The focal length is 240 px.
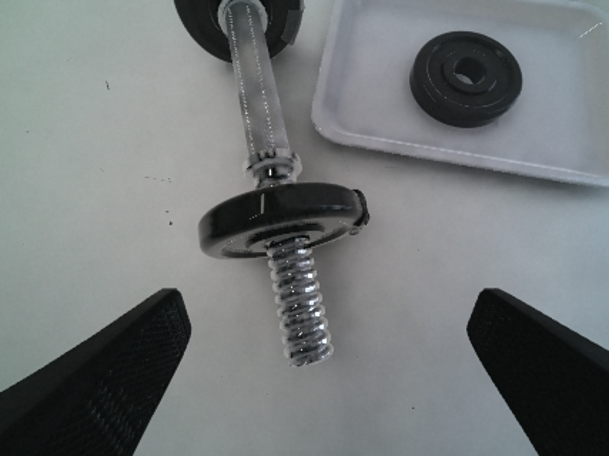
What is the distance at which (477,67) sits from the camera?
0.212m

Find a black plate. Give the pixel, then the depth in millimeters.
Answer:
(287, 211), 101 millimeters

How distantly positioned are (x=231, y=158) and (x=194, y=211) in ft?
0.181

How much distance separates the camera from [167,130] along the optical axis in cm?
22.3

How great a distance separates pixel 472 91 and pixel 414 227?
12.6cm

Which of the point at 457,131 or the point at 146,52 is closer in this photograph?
the point at 457,131

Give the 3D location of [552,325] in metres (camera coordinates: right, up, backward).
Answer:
(0.063, -0.025, -0.059)

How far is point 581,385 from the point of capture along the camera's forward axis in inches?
1.95

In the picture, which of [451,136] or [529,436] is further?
[451,136]

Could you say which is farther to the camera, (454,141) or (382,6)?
(382,6)

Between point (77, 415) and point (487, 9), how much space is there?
0.383 meters

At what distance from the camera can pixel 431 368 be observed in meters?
0.169

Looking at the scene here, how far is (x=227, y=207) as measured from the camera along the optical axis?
106 mm

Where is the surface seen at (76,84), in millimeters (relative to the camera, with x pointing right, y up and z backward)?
(-214, 135, -238)

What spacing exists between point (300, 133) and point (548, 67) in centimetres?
24.9

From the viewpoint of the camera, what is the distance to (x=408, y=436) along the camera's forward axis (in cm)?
16.0

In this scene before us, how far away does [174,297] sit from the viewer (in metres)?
0.079

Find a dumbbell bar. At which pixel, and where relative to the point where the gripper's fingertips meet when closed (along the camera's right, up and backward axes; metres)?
(273,150), offset (-0.027, 0.076, -0.057)

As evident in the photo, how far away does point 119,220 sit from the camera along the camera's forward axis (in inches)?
8.02
